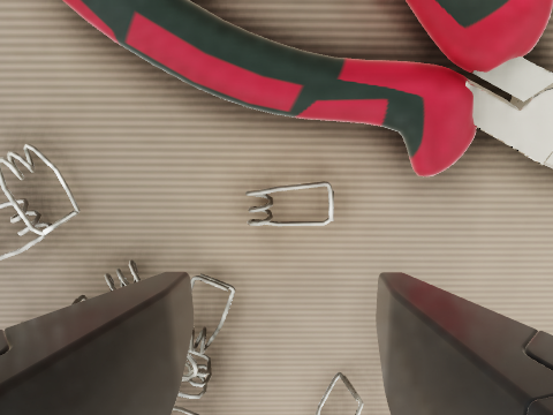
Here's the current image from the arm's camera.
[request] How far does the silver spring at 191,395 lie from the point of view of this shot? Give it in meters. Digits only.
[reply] 0.162
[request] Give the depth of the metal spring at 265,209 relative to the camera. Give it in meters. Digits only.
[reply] 0.139
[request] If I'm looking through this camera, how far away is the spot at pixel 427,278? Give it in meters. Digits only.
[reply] 0.152
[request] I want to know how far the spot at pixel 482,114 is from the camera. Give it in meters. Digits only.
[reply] 0.121
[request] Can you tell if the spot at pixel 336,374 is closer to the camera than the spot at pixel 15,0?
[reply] no
